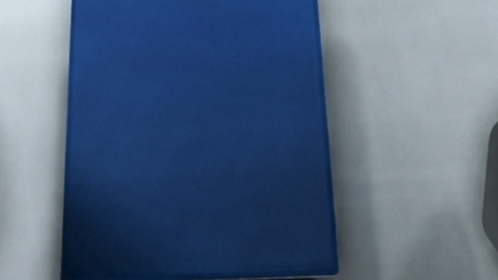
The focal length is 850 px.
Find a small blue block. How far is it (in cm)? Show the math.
Position in the image: (199, 165)
Edge pixels: (66, 129), (327, 120)
Apparent size = sqrt((327 - 66)**2 + (129 - 120)**2) = 261 px
Real size ~ 2.9 cm
Distance from the camera = focal length * real size / apparent size = 850 * 2.9 / 261 = 9.4 cm
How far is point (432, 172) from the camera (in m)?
0.10
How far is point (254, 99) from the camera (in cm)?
9.3
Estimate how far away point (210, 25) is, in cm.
9.7
